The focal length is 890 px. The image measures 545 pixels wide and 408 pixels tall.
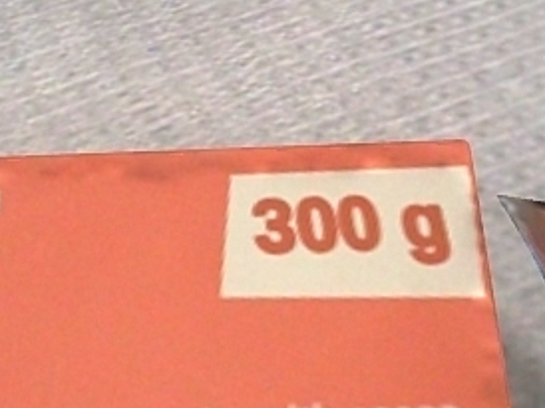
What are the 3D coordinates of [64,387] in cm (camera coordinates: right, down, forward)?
(-2.8, 2.5, 12.0)

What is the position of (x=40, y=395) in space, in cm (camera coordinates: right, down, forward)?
(-3.1, 2.6, 12.0)

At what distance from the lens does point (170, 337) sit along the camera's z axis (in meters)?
0.12

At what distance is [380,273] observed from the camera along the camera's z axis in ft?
0.42

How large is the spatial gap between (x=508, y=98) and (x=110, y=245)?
12.1 cm

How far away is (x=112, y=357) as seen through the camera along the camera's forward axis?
0.12 meters

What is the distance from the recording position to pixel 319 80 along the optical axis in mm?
225

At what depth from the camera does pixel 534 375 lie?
169mm

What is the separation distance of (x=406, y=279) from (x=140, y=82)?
118mm

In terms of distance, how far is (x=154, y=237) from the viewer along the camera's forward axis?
136 mm

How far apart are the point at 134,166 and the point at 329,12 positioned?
113 millimetres

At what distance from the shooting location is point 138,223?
0.451 ft

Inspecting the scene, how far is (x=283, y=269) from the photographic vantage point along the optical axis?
13.1 cm

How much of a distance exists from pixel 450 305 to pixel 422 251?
0.40 inches

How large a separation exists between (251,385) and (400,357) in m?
0.02

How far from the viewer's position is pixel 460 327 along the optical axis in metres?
0.12

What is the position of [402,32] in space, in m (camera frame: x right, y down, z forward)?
(0.034, -0.044, 0.235)
